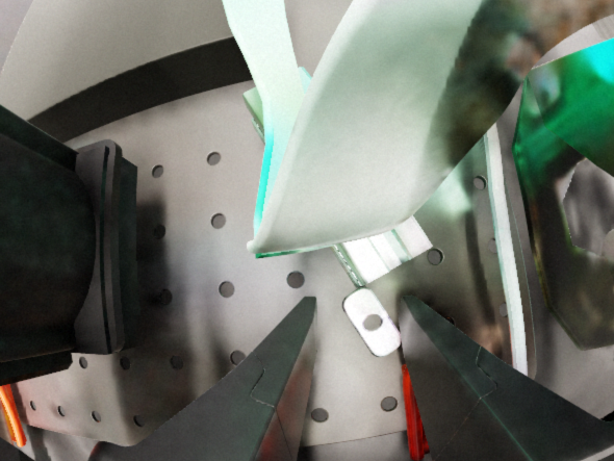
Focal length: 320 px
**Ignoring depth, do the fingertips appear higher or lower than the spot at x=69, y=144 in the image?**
The fingertips are lower in the image.

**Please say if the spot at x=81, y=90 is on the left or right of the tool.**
My answer: left.

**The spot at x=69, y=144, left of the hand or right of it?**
That's left.

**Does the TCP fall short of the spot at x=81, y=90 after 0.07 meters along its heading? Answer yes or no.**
No

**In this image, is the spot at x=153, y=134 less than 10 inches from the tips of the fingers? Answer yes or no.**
Yes

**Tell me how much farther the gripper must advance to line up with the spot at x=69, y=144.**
The spot at x=69, y=144 is 1.9 inches ahead.

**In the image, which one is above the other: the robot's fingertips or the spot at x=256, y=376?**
The robot's fingertips appear above the spot at x=256, y=376 in the image.

